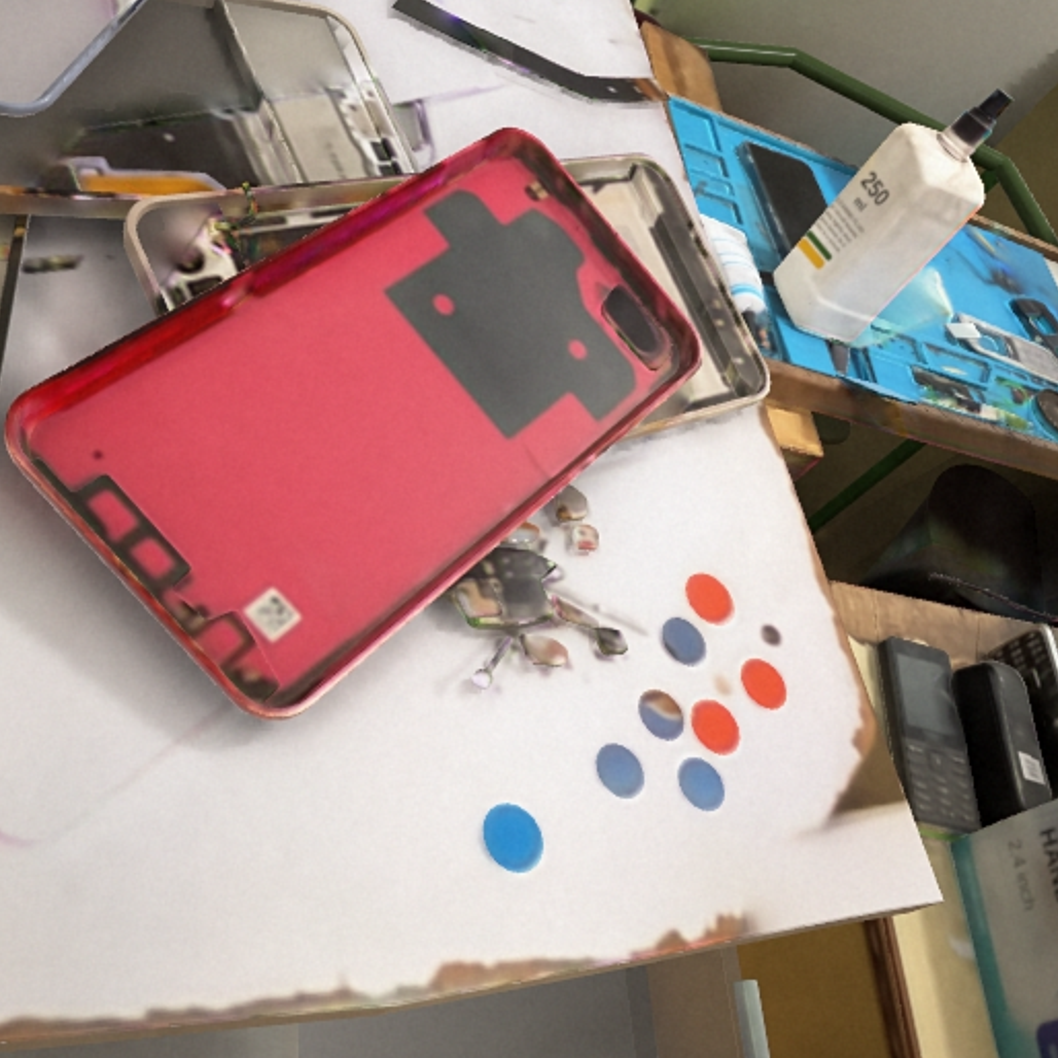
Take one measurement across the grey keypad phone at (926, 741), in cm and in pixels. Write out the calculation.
Actual size ≈ 13.5 cm
Endpoints: (908, 640), (945, 841)
Size in the image = √((945 − 908)² + (841 − 640)²) = 204 px
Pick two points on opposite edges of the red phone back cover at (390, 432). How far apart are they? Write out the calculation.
Actual size ≈ 7.8 cm
Endpoints: (247, 267), (491, 549)
Size in the image = √((491 − 247)² + (549 − 267)²) = 373 px
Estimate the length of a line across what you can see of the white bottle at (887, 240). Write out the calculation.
Actual size ≈ 8.4 cm
Endpoints: (840, 194), (919, 270)
Size in the image = √((919 − 840)² + (270 − 194)²) = 110 px
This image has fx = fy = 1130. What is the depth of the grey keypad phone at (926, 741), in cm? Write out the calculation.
Depth = focal length × actual size / size in the image = 1130 × 13.5 / 204 = 74.8 cm
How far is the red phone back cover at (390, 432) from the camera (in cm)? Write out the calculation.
Depth = focal length × actual size / size in the image = 1130 × 7.8 / 373 = 23.6 cm
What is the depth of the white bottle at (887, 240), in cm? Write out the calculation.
Depth = focal length × actual size / size in the image = 1130 × 8.4 / 110 = 86.3 cm
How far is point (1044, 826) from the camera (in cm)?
64.5
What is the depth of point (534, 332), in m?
0.27
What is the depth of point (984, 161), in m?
1.31
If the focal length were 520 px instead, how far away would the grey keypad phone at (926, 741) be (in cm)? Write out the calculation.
Depth = focal length × actual size / size in the image = 520 × 13.5 / 204 = 34.4 cm
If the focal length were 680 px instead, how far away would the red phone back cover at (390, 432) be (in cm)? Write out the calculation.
Depth = focal length × actual size / size in the image = 680 × 7.8 / 373 = 14.2 cm
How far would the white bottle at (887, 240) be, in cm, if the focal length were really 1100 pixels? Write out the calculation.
Depth = focal length × actual size / size in the image = 1100 × 8.4 / 110 = 84.0 cm
